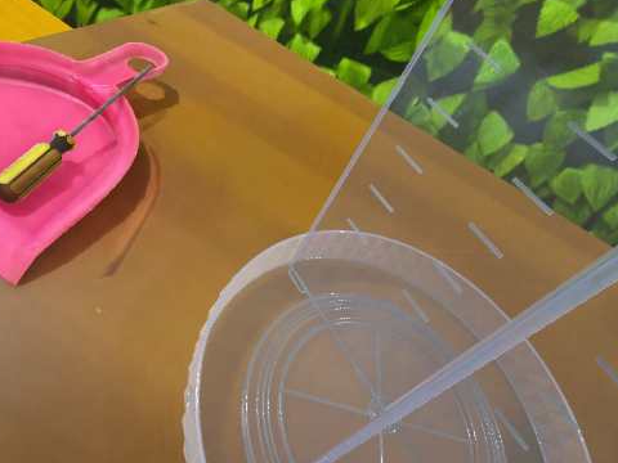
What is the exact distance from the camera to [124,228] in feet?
0.902

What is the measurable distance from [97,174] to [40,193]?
0.039 m

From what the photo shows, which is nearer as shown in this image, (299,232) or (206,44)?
(299,232)

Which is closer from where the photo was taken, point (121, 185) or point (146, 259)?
point (146, 259)

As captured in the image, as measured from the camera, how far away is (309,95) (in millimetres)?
479

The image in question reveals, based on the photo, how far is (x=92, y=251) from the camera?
0.256 metres

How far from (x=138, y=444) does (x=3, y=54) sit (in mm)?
295

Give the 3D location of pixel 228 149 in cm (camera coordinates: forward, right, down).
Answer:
(36.6, -7.1, -7.1)

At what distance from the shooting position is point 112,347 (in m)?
0.225

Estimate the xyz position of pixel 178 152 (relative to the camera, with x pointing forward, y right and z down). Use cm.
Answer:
(34.0, -10.7, -6.4)

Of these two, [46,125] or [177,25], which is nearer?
[46,125]

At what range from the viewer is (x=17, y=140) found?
0.929 ft

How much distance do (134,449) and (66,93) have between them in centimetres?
27.4

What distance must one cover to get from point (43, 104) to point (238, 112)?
0.165 m

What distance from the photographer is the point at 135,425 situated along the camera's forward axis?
0.207 metres

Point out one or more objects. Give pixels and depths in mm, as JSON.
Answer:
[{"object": "screwdriver", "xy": [17, 187], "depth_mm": 243}]

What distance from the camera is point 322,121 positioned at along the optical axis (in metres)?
0.454

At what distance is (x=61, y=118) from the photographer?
311 millimetres
